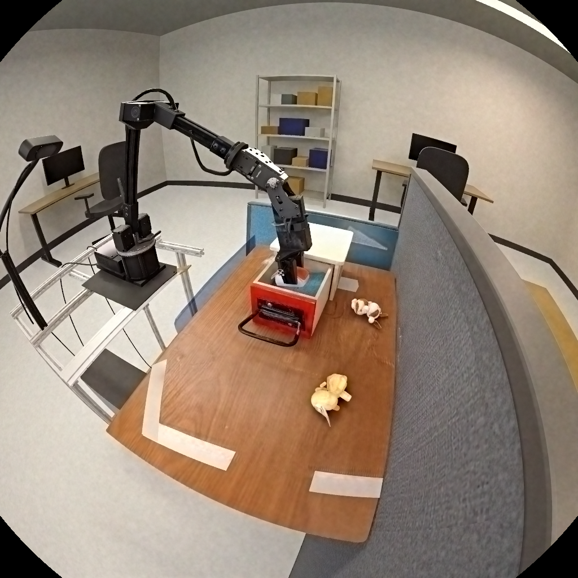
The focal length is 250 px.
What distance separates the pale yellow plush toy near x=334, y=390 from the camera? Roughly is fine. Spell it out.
Thirty-four centimetres
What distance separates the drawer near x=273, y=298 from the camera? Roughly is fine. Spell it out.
Forty-two centimetres
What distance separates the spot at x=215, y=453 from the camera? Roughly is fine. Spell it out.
Twenty-eight centimetres
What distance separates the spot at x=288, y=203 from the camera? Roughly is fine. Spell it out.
Thirty-five centimetres
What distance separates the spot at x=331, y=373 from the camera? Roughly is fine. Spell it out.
Thirty-nine centimetres
